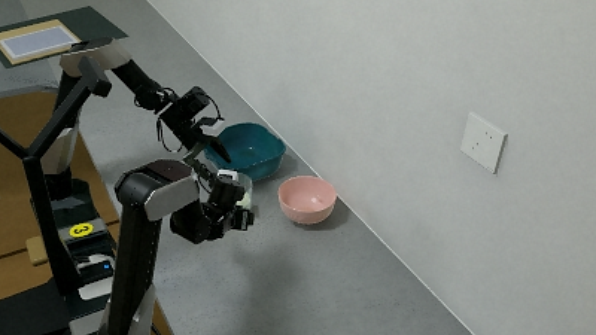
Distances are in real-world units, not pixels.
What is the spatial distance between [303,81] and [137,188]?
0.811 m

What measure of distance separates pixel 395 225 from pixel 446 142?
0.309 m

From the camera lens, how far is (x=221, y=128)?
1431mm

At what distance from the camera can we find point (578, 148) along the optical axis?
948 mm

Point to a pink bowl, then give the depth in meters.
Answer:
(298,197), 1.611 meters

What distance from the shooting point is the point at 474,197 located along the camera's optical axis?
3.869ft

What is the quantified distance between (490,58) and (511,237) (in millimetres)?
323

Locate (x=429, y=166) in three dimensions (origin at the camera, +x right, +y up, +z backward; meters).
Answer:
(0.269, 0.004, -1.271)

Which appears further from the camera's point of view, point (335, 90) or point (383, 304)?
point (335, 90)

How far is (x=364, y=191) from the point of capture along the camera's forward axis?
152.7 centimetres

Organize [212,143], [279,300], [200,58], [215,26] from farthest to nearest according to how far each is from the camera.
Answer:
[200,58] > [215,26] > [212,143] > [279,300]

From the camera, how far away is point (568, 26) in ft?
2.969

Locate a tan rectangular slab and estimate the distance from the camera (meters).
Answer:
(42, 27), 2.491 meters

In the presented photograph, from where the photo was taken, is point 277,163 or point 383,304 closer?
point 383,304

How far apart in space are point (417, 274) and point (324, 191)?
328mm

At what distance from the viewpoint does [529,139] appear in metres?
1.025

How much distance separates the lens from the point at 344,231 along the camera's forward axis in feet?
5.042

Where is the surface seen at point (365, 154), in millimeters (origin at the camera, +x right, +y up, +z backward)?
(161, 33, -1473)

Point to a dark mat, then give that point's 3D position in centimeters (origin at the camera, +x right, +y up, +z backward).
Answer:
(84,20), at (-95.7, 66.2, -259.1)

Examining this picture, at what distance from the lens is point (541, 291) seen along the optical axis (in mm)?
1097
